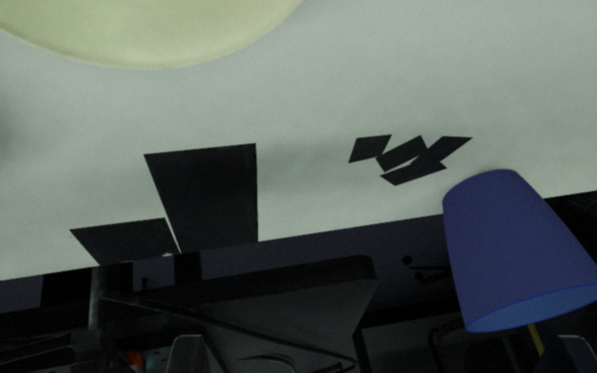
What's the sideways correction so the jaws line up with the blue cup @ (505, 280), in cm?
Close to 8.6 cm to the right.
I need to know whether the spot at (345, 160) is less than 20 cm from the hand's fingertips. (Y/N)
Y
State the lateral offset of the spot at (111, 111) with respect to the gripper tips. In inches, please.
Should be 3.6 in to the left.
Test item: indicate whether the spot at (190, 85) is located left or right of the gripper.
The spot at (190, 85)? left.
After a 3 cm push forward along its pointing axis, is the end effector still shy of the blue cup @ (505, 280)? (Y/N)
Y
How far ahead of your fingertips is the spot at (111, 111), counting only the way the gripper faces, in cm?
7.8 cm along the approach axis.
